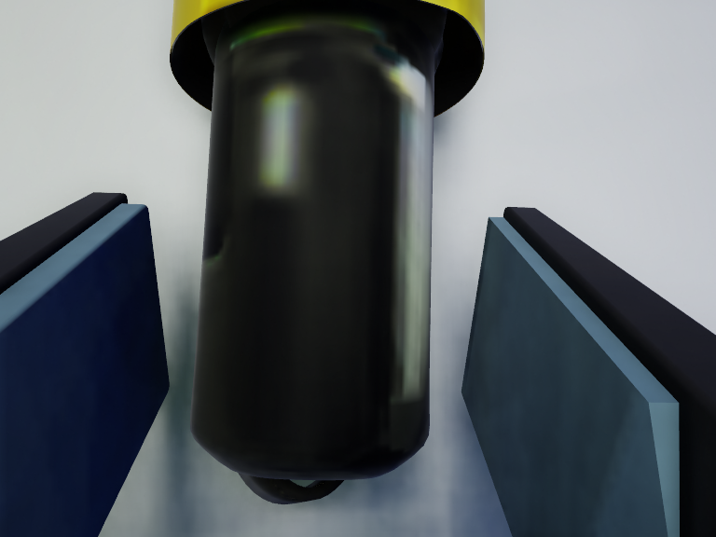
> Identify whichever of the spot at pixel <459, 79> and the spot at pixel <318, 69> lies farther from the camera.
The spot at pixel <459, 79>
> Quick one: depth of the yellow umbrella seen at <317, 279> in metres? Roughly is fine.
Approximately 0.06m
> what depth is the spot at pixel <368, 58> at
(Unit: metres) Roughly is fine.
Approximately 0.06m
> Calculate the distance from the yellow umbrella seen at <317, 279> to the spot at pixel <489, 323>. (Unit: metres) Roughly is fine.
Approximately 0.02m
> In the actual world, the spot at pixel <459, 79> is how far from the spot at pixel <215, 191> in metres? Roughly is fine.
Approximately 0.04m
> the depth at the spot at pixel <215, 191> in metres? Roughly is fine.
Approximately 0.07m
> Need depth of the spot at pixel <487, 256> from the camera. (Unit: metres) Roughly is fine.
Approximately 0.07m
